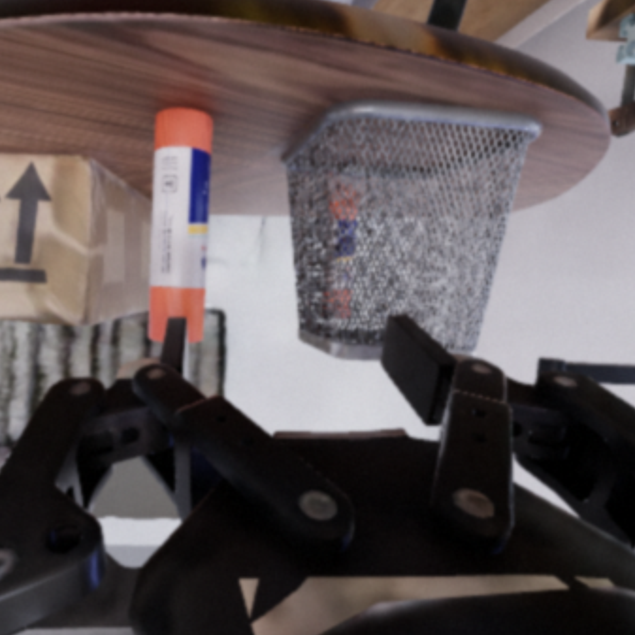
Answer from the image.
In terms of depth, which comes first from the camera: the brown cardboard box at <85, 266> or the grey mesh basket at <377, 110>?
[1] the brown cardboard box
[2] the grey mesh basket
=> 2
In terms of depth, which comes first from the camera: point <634, 202> or the glue stick at <172, 178>?
[1] the glue stick at <172, 178>
[2] point <634, 202>
=> 1
In terms of depth, which comes first from the camera: point <138, 345> or point <53, 541>?
[1] point <53, 541>
[2] point <138, 345>
=> 1
In terms of depth, which comes first from the camera: point <357, 97> or point <191, 460>?
[1] point <357, 97>
[2] point <191, 460>
=> 2
